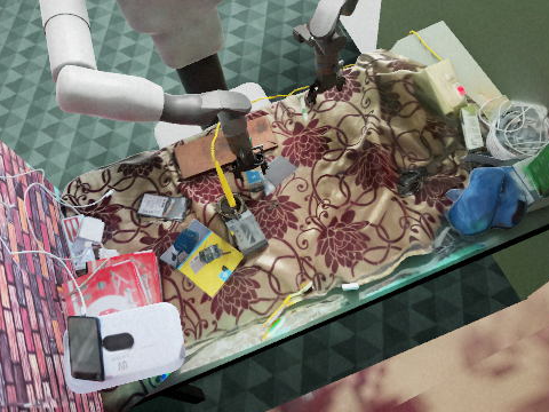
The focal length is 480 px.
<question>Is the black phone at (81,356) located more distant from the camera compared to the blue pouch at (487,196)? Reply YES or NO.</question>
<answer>NO.</answer>
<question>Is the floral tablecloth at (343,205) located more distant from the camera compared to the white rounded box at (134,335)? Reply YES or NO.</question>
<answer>YES.</answer>
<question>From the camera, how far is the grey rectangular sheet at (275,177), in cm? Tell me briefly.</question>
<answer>The range from the camera to the grey rectangular sheet at (275,177) is 134 centimetres.</answer>
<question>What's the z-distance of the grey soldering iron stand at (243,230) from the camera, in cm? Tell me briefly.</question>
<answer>The camera sees the grey soldering iron stand at (243,230) at a depth of 122 centimetres.</answer>
